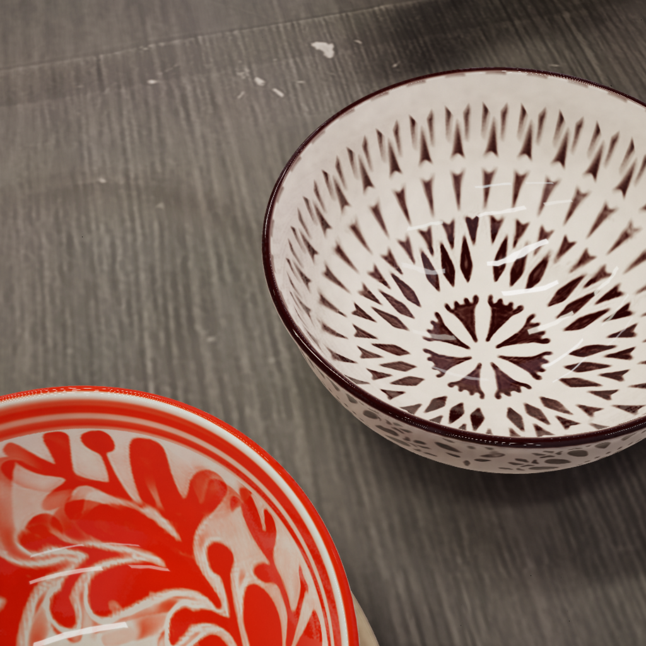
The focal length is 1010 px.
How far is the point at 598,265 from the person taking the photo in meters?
0.27

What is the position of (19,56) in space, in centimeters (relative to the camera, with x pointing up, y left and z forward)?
(9.9, 11.2, 37.3)

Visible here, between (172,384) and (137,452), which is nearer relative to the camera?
(137,452)

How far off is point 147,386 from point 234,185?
80 mm

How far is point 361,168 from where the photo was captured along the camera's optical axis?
0.27 metres

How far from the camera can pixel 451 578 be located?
0.25m

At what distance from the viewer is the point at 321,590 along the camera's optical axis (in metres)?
0.18

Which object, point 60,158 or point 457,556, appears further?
point 60,158

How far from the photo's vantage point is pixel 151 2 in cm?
38.9

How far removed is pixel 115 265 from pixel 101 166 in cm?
4.4

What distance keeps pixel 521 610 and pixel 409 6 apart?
235 millimetres

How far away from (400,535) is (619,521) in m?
0.06

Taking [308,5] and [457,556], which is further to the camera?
[308,5]

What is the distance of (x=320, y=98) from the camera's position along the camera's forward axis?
0.35 meters

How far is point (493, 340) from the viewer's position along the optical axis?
0.901 ft

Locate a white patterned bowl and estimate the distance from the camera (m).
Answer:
(465, 313), 0.279 m

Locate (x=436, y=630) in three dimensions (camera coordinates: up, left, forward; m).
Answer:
(-0.073, -0.027, 0.240)

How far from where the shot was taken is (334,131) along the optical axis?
259mm
